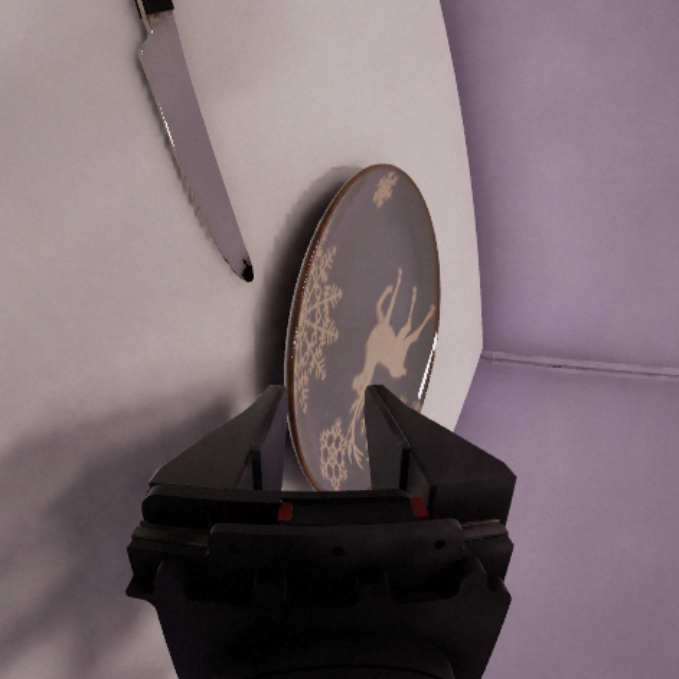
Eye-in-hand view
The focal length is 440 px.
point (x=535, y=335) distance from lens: 27.6 inches
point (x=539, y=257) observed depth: 23.7 inches
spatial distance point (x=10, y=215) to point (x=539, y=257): 25.5 inches
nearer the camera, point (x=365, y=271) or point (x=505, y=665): point (x=365, y=271)
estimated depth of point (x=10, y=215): 3.6 inches
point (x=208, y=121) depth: 5.8 inches
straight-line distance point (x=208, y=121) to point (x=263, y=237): 2.3 inches
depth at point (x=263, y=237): 7.4 inches
